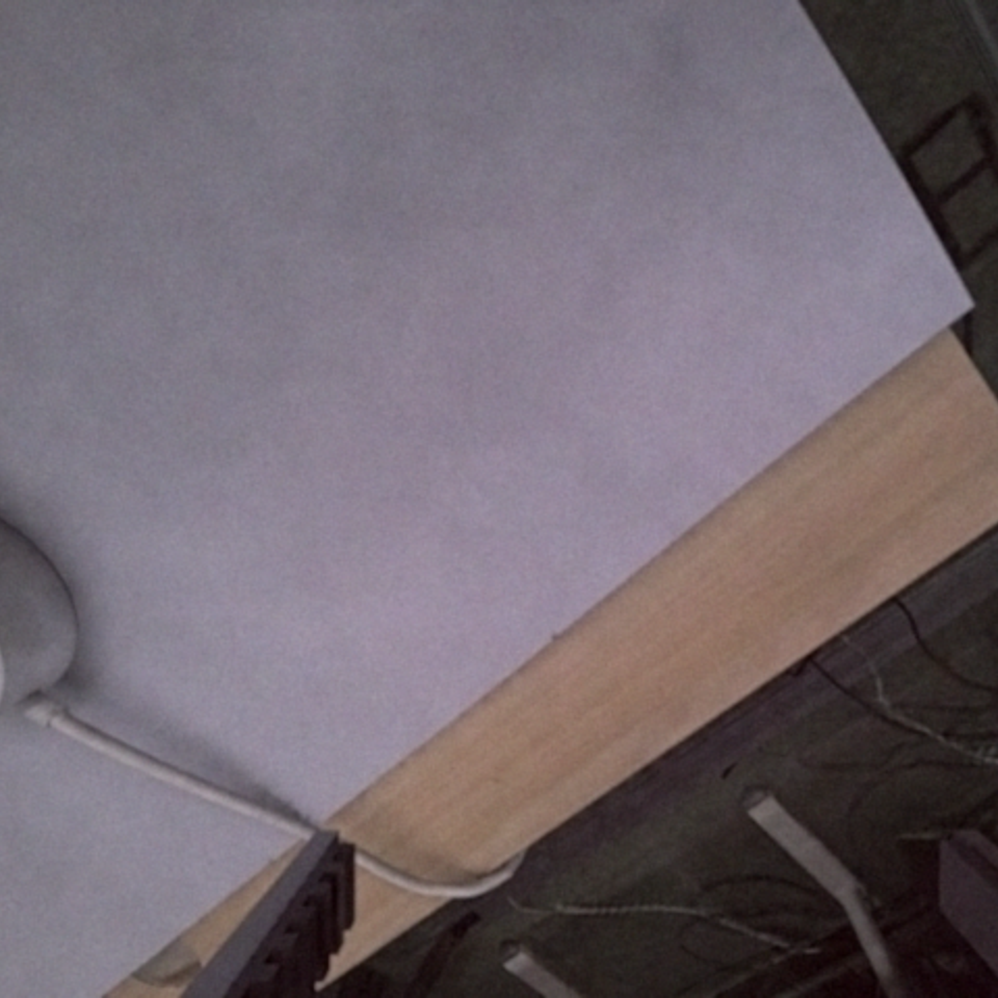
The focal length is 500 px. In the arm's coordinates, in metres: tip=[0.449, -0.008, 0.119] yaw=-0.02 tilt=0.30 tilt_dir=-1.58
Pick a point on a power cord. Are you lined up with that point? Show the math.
Power cord: pixel (181, 776)
Where the gripper would land: (601, 549)
Gap right in the picture ≈ -0.185 m
Gap up in the picture ≈ -0.105 m
Picture right, in the arm's axes = (cos(yaw), sin(yaw)) = (cos(-0.02), sin(-0.02)) = (1.000, -0.020)
Picture up, in the arm's axes = (-sin(yaw), cos(yaw)) = (0.020, 1.000)
Move = gap right · picture right + gap up · picture up = -0.185 · (1.000, -0.020) + (-0.105) · (0.020, 1.000) = (-0.187, -0.101) m
Goal = tip + move = (0.449, -0.008) + (-0.187, -0.101) = (0.262, -0.109) m
Length of the move = √((-0.187)² + (-0.101)²) = 0.213 m
Lined up (within 0.02 m)? 0.213 ≥ 0.02, so no
